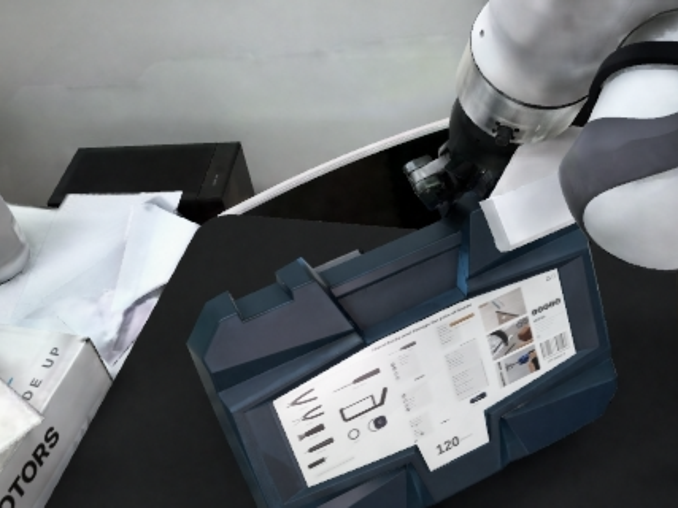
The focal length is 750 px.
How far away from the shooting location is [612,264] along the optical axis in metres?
1.00

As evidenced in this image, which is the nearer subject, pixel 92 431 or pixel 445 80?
pixel 92 431

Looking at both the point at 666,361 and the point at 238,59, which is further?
the point at 238,59

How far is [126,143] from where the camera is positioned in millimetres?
2032

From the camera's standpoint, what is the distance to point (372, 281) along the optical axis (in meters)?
0.65

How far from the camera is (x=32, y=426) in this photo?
31.01 inches

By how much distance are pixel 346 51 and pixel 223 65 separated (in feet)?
1.01

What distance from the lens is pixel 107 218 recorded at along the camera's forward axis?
4.113 feet

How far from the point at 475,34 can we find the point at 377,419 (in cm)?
36.0

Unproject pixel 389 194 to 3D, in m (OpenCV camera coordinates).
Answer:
(0.114, -0.134, 1.687)

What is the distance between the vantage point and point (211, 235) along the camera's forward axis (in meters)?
1.15

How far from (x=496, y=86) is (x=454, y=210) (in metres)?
0.22

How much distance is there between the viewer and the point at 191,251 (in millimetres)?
1130

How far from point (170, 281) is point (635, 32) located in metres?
0.81

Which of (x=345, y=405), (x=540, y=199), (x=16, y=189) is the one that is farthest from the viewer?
(x=16, y=189)

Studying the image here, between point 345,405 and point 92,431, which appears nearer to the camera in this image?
point 345,405

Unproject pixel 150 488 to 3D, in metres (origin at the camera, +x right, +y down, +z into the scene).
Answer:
(-0.216, 0.268, 0.861)

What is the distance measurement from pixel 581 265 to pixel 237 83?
4.348 ft

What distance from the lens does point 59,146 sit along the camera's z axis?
2063 millimetres

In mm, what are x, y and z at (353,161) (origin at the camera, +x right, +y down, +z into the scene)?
(30, -197, 1588)

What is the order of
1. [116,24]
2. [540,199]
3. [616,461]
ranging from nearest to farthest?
[540,199], [616,461], [116,24]

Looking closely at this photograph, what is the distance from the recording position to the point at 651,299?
3.114 ft

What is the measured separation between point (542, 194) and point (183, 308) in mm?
673
